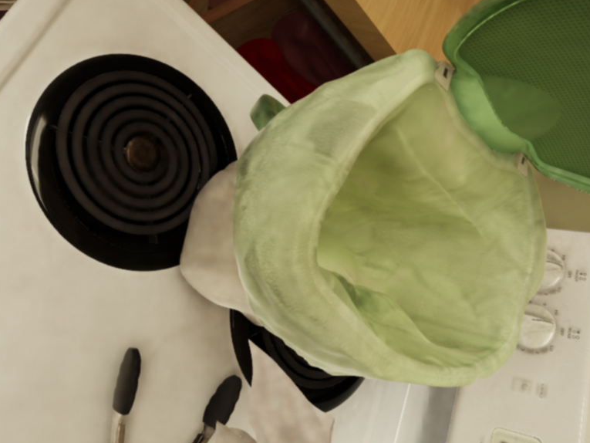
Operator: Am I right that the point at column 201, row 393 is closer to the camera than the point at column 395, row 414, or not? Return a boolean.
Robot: true
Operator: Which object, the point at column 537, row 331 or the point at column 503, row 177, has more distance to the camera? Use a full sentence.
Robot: Between the point at column 537, row 331 and the point at column 503, row 177, the greater distance from the camera belongs to the point at column 537, row 331.
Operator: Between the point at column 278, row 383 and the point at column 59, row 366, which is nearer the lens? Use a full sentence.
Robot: Of the point at column 59, row 366 and the point at column 278, row 383, the camera is closer to the point at column 278, row 383.
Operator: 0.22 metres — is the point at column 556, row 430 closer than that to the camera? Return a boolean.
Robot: false
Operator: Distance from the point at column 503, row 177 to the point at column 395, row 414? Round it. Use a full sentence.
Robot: The distance of the point at column 395, row 414 from the point at column 503, row 177 is about 0.38 metres.
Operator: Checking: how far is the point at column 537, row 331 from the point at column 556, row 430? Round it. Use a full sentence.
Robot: The estimated distance from the point at column 556, row 430 to the point at column 537, row 331 is 0.10 metres.
